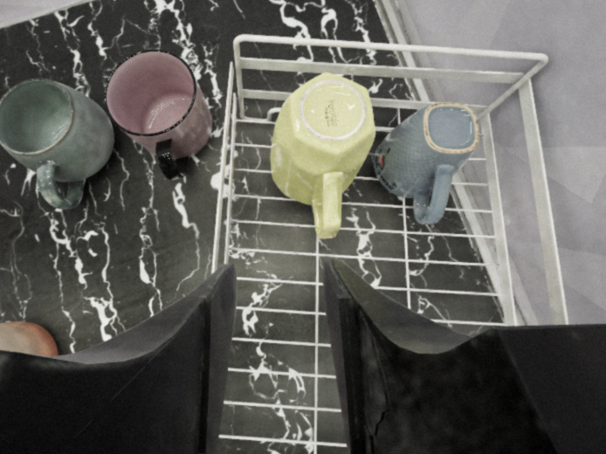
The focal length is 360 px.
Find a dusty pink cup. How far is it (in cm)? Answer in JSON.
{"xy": [174, 107], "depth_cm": 42.4}
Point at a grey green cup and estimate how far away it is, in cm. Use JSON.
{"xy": [39, 118], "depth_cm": 40.7}
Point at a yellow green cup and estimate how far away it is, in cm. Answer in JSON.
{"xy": [334, 134], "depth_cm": 24.8}
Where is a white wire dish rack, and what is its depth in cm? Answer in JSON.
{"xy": [551, 264], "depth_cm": 28.0}
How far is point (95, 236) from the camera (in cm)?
40.7
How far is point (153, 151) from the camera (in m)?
0.38
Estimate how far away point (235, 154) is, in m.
0.42
